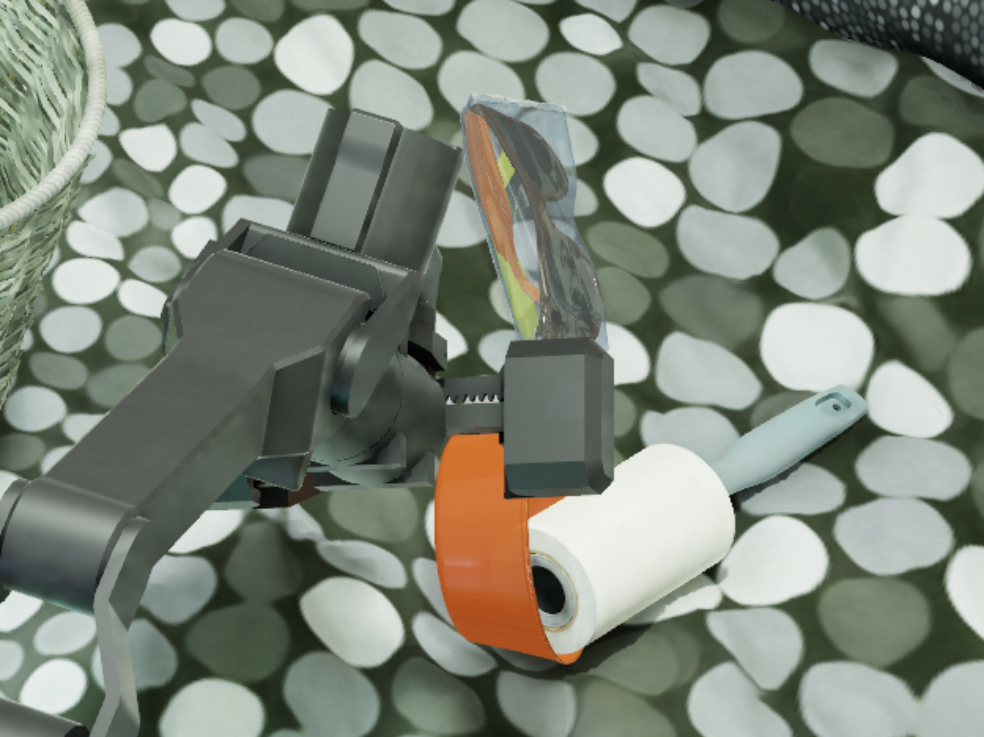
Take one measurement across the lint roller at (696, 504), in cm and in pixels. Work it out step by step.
Actual size ≈ 5.8 cm
Edge pixels: (658, 444), (727, 553)
Size in the image = sqrt((727 - 658)^2 + (553 - 444)^2) = 129 px
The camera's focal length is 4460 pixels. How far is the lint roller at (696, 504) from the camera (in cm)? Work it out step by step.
Distance from the camera = focal length * actual size / size in the image = 4460 * 5.8 / 129 = 200.5 cm
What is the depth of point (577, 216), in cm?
221.1
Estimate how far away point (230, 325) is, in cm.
162.3
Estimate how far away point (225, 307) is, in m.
1.631
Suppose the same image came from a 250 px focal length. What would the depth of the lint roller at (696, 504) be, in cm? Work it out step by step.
Distance from the camera = focal length * actual size / size in the image = 250 * 5.8 / 129 = 11.2 cm
